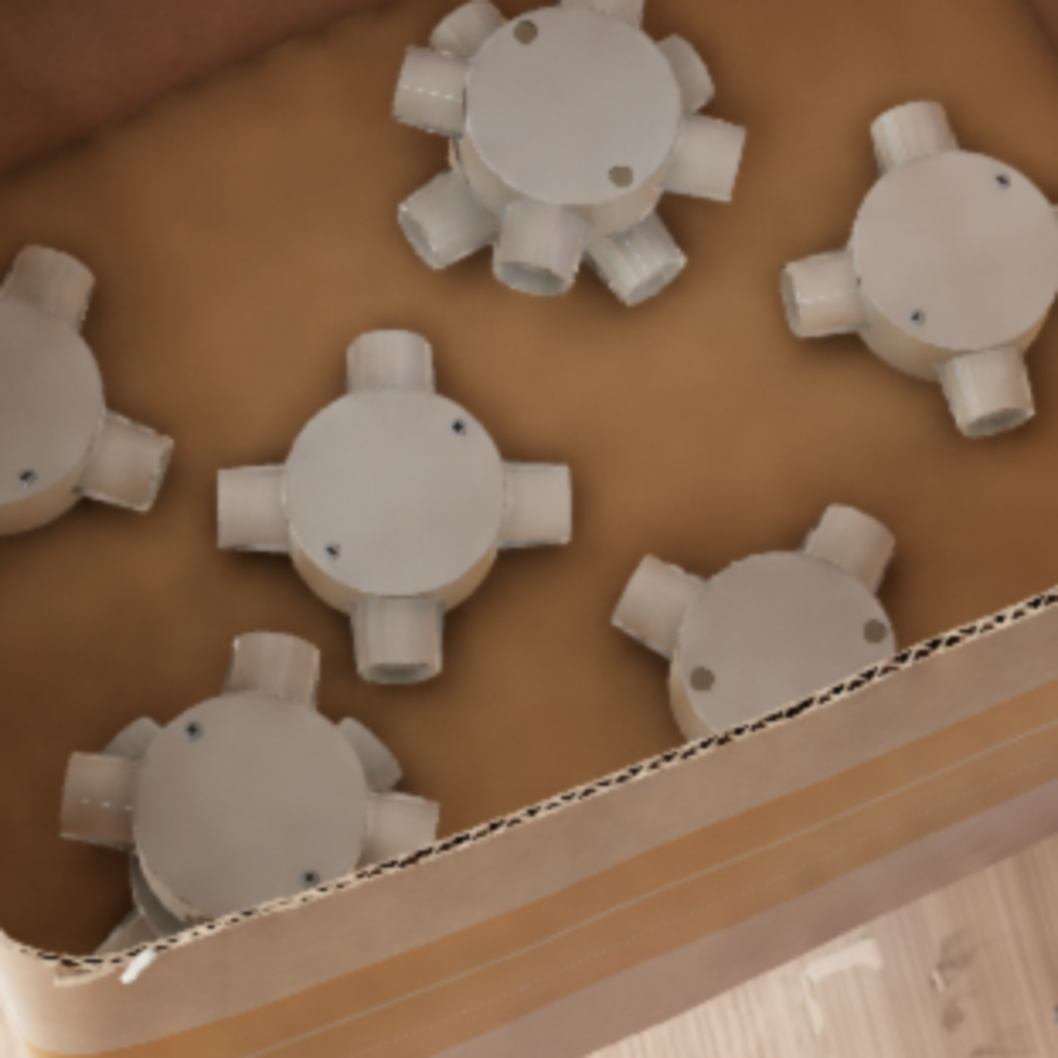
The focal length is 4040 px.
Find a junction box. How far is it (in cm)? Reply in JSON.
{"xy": [940, 287], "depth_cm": 117.4}
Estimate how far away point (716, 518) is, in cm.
117.5
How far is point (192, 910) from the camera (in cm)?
107.0
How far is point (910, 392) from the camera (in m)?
1.19
